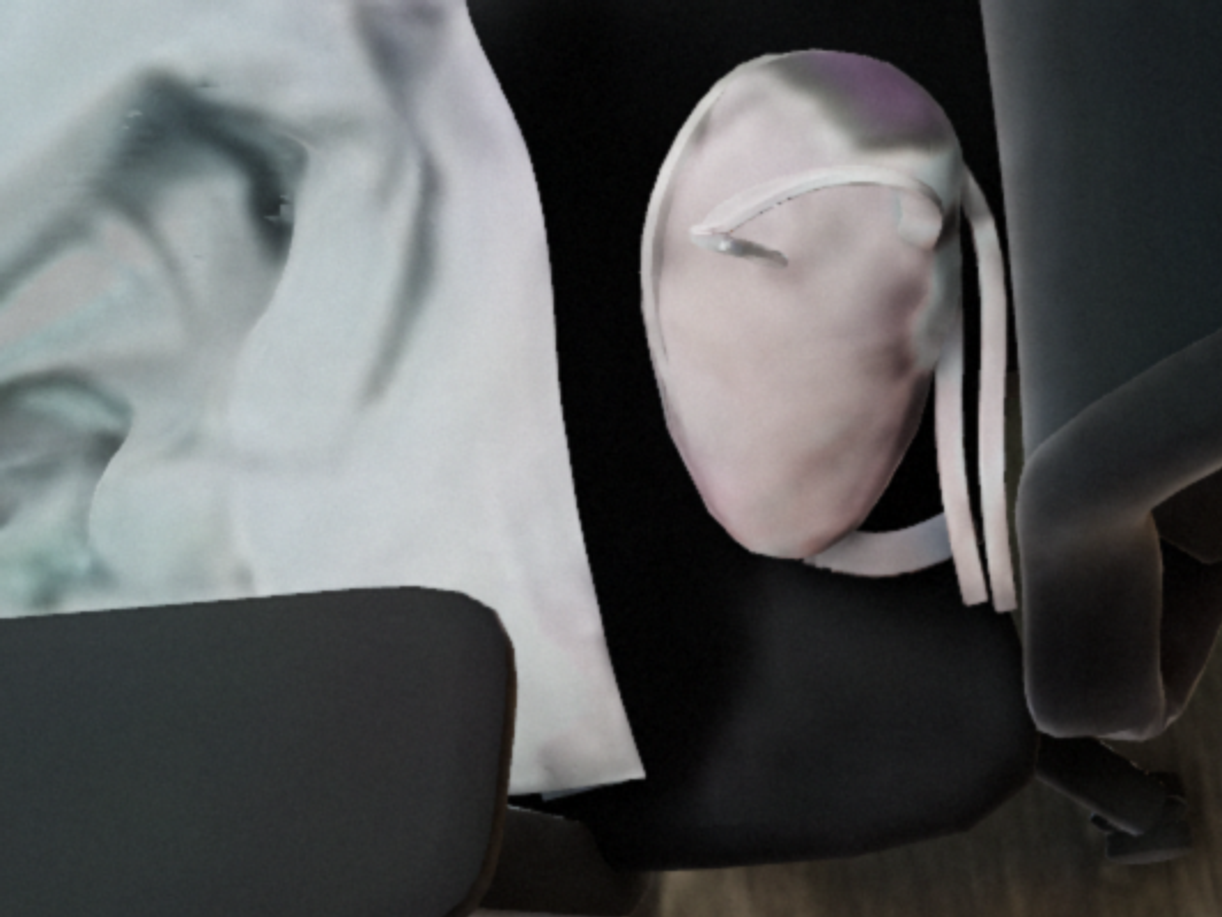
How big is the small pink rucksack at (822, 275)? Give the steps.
Real span: about 18.6 cm
Endpoints: (814, 51), (833, 571)
Span in the image = sqrt((833 - 814)^2 + (571 - 51)^2) = 520 px
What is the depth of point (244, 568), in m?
0.585
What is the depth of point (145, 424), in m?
0.625
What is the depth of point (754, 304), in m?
0.570
